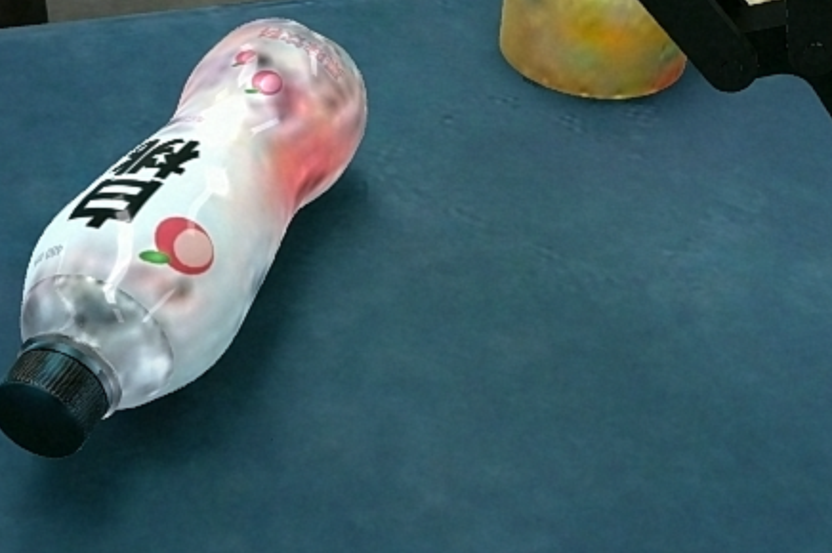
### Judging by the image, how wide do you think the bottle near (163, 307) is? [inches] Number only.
2.3

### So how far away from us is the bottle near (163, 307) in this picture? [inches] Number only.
16.0

